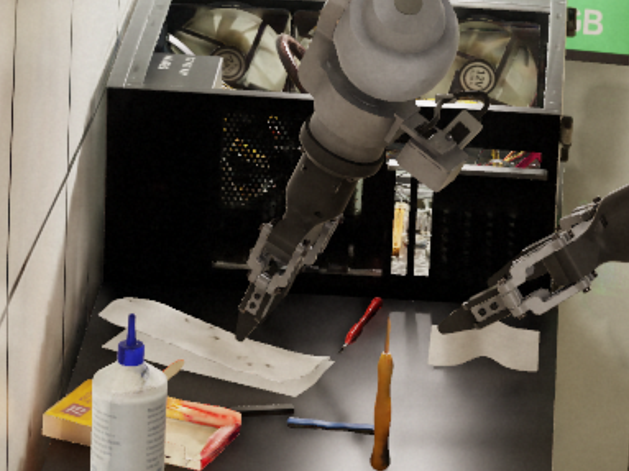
1. Which is nearest the camera out of pixel (611, 30) and the white alcohol bottle near (130, 457)?
white alcohol bottle near (130, 457)
2. Give the depth of the white paper towel near (204, 352) relative to the camera. (in m) Leave out the unit.
3.46
3. I want to know how far the white alcohol bottle near (130, 457) is from the white paper towel near (204, 352). (in m) Leave out the unit.
0.25
4. Can you tell me which is farther away, pixel (406, 151) or pixel (240, 281)?
pixel (240, 281)
5. depth of pixel (155, 363)
(in m) Leave out the unit.
3.49
